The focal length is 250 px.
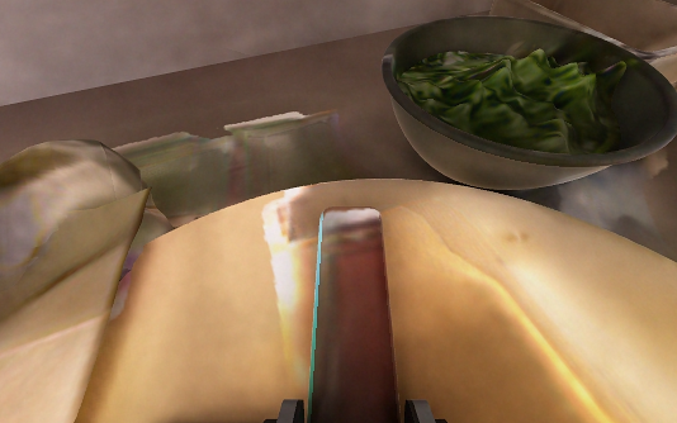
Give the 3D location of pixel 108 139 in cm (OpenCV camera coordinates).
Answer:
(-26.4, -7.9, 30.1)

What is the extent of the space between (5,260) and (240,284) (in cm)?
12.6

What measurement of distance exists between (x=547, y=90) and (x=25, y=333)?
0.387 metres

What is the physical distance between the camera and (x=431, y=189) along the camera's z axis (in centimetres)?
18.2

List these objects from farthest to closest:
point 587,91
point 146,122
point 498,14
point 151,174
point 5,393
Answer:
point 498,14 > point 146,122 > point 151,174 > point 587,91 > point 5,393

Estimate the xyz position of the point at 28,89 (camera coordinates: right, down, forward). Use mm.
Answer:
(-405, -156, 348)

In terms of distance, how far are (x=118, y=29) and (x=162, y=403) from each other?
1.431ft

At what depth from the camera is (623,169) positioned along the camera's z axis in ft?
0.828

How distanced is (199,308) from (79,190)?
0.387ft

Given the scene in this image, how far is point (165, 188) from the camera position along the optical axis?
25.5 centimetres

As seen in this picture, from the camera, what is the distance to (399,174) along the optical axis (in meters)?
0.257

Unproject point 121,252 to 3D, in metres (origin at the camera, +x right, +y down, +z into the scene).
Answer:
(-0.116, 0.023, 0.136)

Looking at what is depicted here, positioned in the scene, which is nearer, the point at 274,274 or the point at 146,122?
the point at 274,274

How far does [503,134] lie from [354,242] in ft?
0.579

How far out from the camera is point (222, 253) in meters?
0.156

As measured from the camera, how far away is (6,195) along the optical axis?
5.76 inches

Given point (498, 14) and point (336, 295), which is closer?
point (336, 295)

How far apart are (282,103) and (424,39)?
0.180 m

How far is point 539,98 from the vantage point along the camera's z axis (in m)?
0.230

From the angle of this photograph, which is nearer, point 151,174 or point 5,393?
point 5,393

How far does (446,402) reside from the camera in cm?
10.8

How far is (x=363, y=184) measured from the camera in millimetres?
187

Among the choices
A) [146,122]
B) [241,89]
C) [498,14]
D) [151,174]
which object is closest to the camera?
[151,174]
